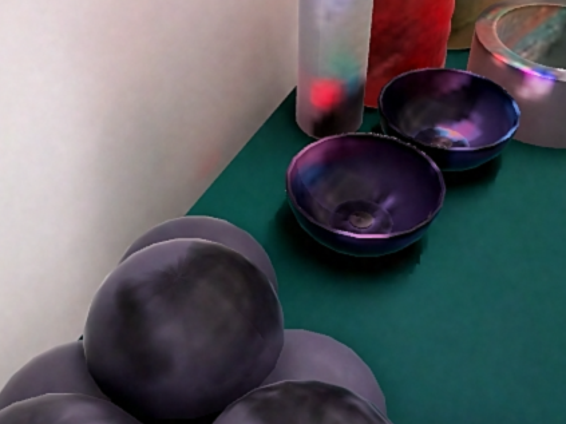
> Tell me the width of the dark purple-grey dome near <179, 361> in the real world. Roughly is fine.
about 0.07 m
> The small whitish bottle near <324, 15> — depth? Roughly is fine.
about 0.39 m
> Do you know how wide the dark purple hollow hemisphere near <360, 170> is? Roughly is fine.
about 0.08 m
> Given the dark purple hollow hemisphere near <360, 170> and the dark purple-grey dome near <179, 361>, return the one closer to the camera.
the dark purple-grey dome
